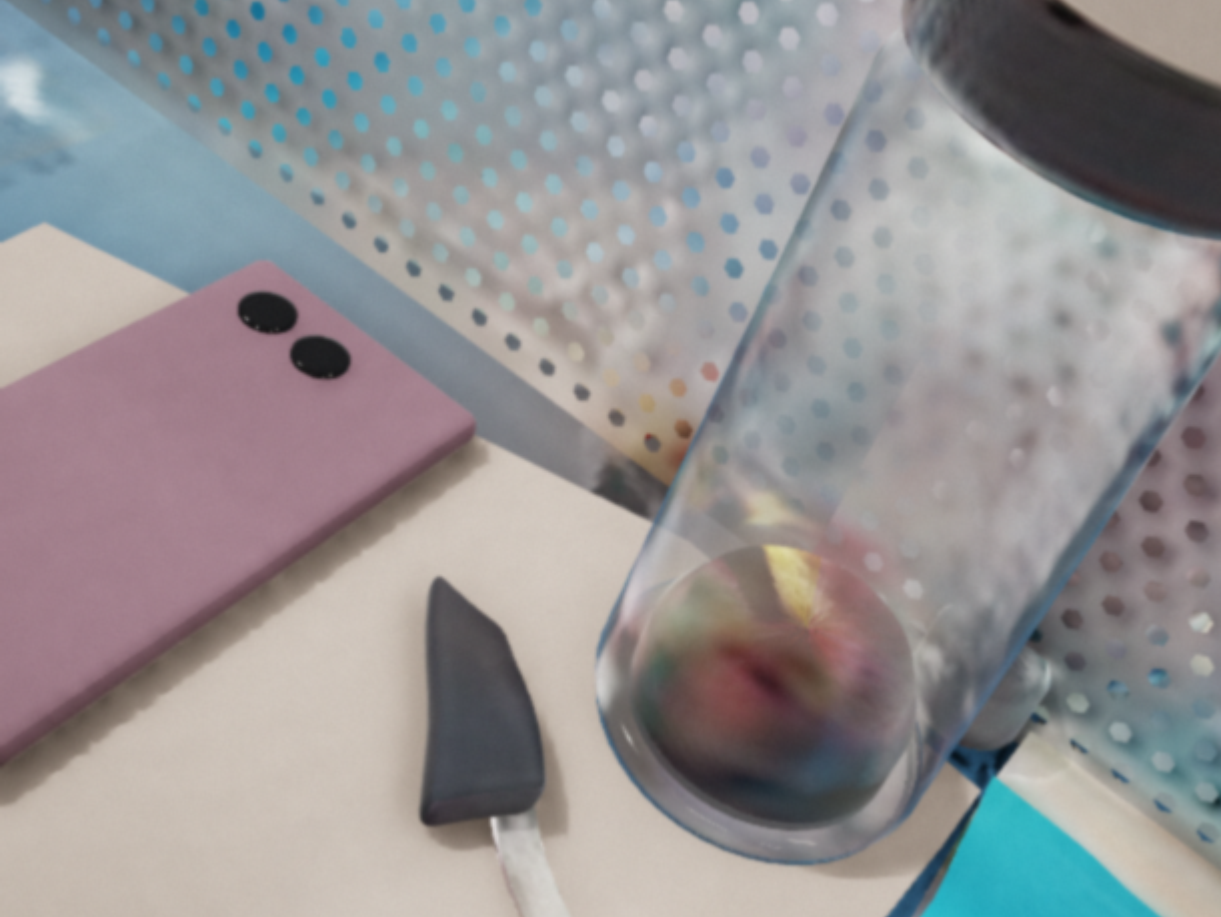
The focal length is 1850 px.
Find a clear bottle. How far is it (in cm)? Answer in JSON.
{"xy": [907, 301], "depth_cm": 30.2}
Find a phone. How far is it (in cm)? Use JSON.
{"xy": [113, 449], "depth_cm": 39.0}
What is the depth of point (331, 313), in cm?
44.7
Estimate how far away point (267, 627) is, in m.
0.38
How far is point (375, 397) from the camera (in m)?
0.43
